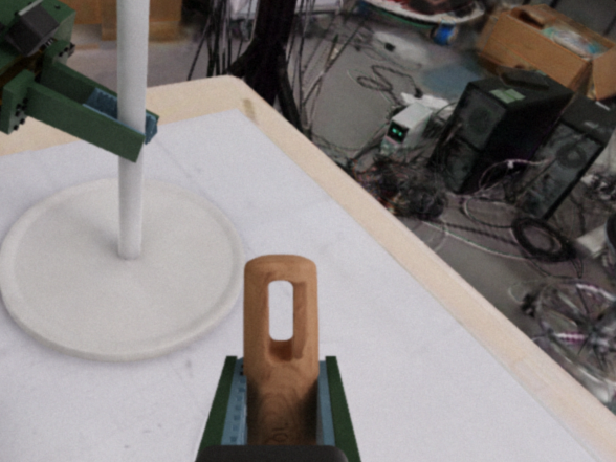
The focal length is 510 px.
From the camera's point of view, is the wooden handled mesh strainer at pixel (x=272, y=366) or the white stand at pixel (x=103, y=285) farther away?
The white stand.
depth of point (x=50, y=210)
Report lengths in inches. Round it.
18 in.
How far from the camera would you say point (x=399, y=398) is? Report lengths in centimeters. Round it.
42 cm.
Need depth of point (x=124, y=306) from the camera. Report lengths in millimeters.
409 mm.
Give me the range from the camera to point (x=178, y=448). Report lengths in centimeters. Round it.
35 cm.
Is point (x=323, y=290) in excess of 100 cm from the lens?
No.
